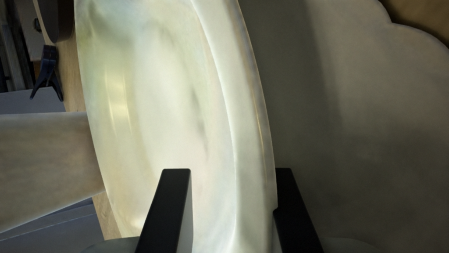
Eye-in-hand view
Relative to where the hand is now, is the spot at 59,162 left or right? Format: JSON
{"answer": "left"}
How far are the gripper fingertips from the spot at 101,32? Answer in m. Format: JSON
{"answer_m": 0.124}
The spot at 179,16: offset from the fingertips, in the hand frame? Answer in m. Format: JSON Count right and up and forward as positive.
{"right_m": -0.017, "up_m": 0.043, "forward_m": 0.053}
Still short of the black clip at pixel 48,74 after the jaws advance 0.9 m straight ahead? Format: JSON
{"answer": false}
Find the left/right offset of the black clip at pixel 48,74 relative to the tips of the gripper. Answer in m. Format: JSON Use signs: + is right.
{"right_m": -0.212}
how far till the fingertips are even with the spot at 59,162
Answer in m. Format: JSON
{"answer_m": 0.129}
